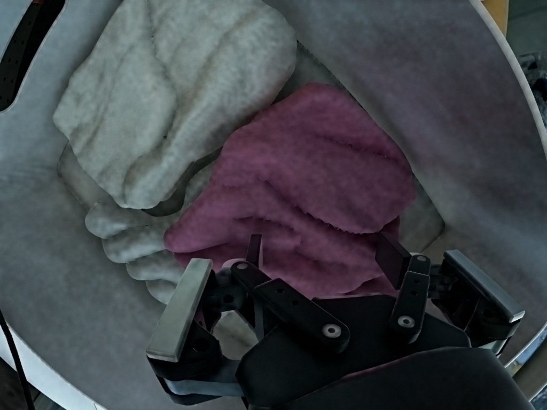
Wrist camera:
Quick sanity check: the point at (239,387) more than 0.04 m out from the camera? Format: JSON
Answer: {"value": true}
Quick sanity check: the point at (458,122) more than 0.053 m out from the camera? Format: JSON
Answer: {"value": true}
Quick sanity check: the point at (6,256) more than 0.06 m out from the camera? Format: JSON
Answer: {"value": true}
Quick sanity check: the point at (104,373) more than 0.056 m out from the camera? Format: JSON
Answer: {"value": true}
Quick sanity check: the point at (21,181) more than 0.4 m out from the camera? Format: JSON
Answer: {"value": false}
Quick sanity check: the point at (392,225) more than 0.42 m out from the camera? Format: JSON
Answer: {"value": false}
